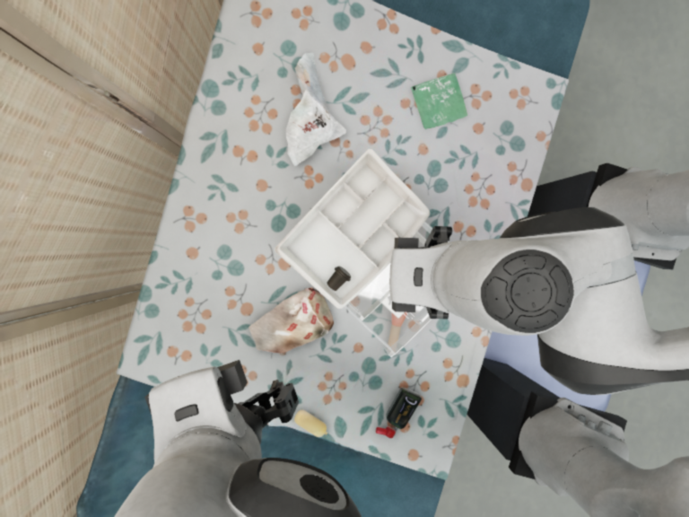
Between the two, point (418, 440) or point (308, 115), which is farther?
point (418, 440)

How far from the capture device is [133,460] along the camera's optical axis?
0.869 metres

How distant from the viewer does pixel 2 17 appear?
0.465m

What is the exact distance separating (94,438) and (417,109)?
1.051m

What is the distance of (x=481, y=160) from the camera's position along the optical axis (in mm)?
891

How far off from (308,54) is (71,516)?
1078mm

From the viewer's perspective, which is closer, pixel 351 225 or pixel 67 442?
pixel 351 225

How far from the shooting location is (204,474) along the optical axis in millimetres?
308

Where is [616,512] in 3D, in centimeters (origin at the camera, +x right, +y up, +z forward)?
(41.7, -38.9, 65.7)

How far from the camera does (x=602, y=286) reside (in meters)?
0.382

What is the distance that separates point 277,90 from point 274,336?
491 mm

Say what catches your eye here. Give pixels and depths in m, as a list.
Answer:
- green tea bag packet (431, 101): 0.876 m
- dark green bottle (409, 400): 0.866 m

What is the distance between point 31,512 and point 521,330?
93.8 centimetres

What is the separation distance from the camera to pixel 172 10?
0.885 meters

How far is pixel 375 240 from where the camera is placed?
2.263ft

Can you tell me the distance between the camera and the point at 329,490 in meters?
0.326

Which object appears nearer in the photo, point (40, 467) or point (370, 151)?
point (370, 151)

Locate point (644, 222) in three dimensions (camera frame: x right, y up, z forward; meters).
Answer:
(0.536, 0.065, 0.766)
